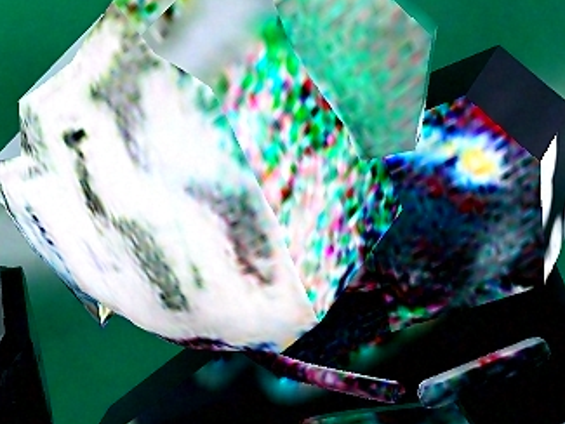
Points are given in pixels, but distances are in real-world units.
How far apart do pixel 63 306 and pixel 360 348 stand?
100 mm

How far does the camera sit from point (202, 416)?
0.436 ft

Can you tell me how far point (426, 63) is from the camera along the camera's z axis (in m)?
0.091

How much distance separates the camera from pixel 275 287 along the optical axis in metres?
0.090

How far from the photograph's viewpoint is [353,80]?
9.1 centimetres

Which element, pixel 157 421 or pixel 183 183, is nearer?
pixel 183 183

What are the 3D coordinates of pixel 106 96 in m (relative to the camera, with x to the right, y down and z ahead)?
(-0.016, -0.010, 0.093)

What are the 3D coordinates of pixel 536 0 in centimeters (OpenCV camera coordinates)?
(4.7, -3.9, 18.8)

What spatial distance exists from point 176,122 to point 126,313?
0.094ft

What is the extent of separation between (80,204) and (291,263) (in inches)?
1.05

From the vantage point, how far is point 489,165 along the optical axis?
0.108 metres

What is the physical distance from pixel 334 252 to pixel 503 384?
46mm

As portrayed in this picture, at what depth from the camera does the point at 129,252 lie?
10.1 centimetres

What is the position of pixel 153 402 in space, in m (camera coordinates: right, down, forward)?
(-0.017, 0.025, 0.134)

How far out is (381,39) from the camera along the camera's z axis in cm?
9.0

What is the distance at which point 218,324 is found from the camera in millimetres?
98

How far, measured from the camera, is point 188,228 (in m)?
0.093

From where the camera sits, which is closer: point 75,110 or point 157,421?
point 75,110

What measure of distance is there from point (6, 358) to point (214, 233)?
0.032m
